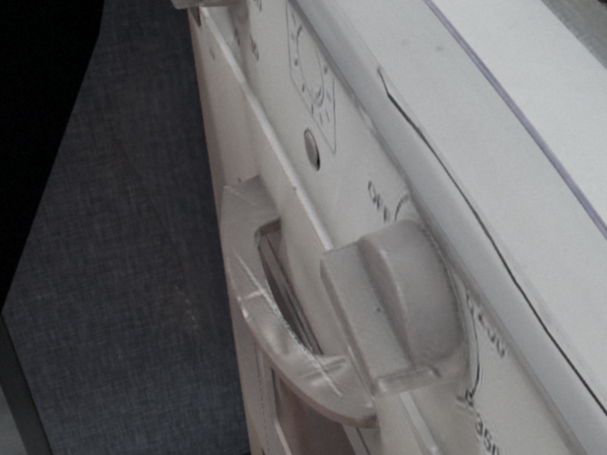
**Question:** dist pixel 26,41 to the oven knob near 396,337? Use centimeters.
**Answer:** 39.6 cm

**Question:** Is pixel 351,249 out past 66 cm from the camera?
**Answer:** no

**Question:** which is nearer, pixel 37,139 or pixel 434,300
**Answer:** pixel 434,300

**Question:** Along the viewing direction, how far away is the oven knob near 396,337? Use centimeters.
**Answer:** 26.6 cm

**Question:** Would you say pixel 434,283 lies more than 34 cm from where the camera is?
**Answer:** no

